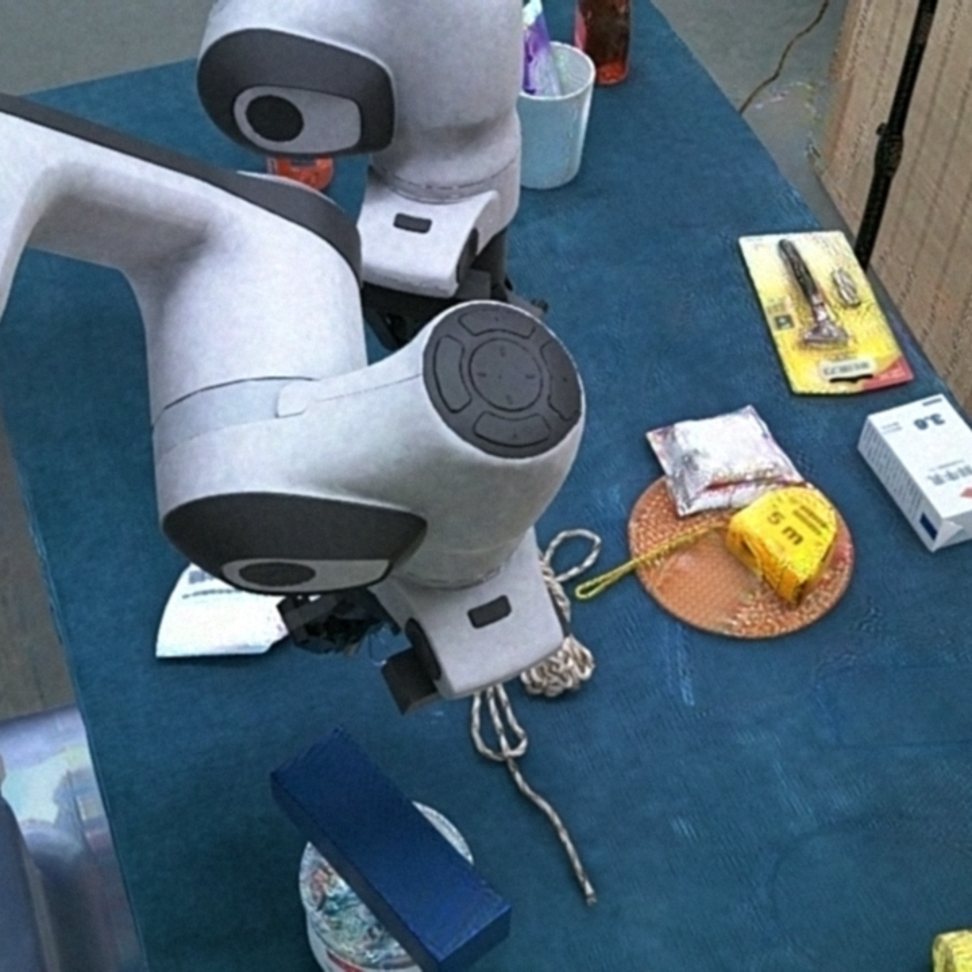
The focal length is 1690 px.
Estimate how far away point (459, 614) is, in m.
0.786
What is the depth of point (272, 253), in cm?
70.8
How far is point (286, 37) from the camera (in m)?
0.890
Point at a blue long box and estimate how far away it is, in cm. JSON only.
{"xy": [429, 872], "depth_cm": 94.3}
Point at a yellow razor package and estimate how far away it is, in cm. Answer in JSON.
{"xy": [826, 331], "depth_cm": 133.9}
